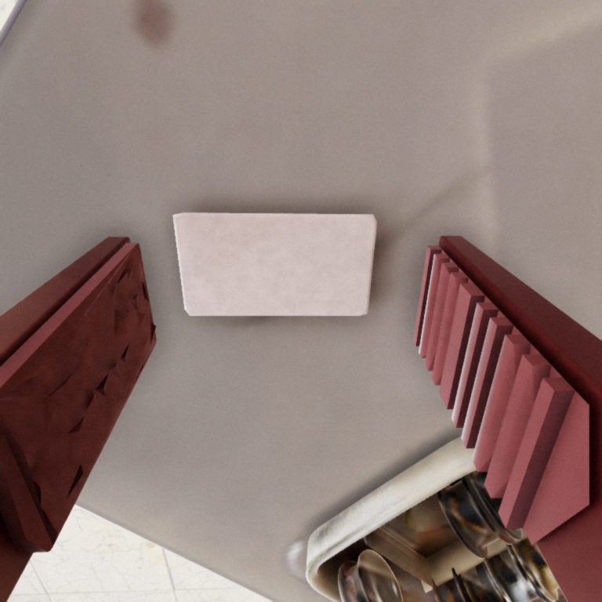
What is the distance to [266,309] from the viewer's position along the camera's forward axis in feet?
0.31

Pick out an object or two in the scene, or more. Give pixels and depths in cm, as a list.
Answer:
- small white label (251, 247): 8.9 cm

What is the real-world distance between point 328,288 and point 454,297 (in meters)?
0.04

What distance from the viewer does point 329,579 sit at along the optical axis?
13.5cm

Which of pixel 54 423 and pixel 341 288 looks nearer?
pixel 54 423

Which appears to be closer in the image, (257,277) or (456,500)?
(257,277)

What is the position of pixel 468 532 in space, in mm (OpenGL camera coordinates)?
(43, -60, -108)

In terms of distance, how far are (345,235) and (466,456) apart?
68 mm

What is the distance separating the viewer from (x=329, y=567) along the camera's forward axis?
0.14m

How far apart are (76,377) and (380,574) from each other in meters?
0.12

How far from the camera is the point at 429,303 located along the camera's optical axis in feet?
0.24

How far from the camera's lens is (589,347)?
44 mm

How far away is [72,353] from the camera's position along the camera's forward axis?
51 millimetres

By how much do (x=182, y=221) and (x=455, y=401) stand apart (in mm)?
61

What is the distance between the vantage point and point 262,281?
9.3 centimetres

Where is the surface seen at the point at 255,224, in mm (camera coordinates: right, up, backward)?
(-9, 16, -87)

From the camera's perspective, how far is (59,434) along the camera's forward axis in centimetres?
4.8

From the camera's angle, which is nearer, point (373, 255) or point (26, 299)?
point (26, 299)
